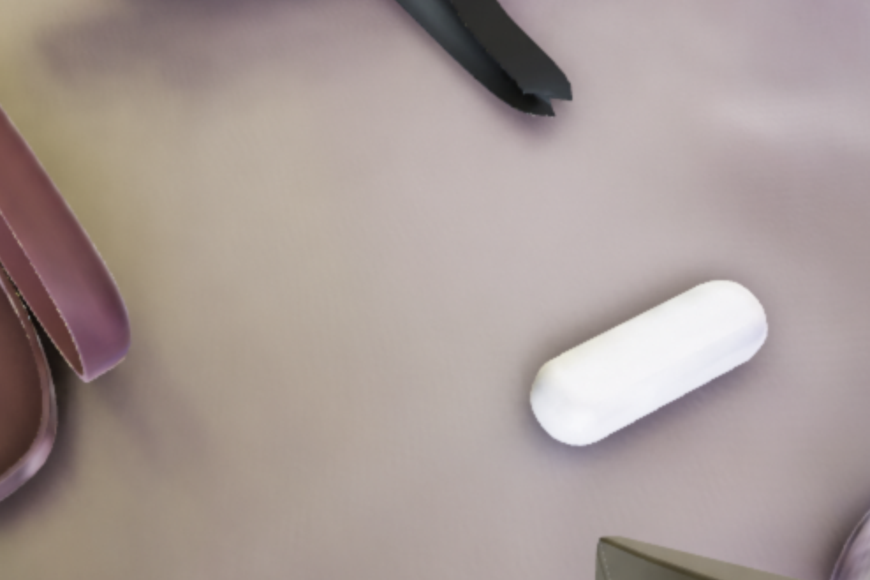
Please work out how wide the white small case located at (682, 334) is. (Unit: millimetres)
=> around 23 mm
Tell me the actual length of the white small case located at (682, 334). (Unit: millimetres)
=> around 69 mm
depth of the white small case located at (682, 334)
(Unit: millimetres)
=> around 259 mm
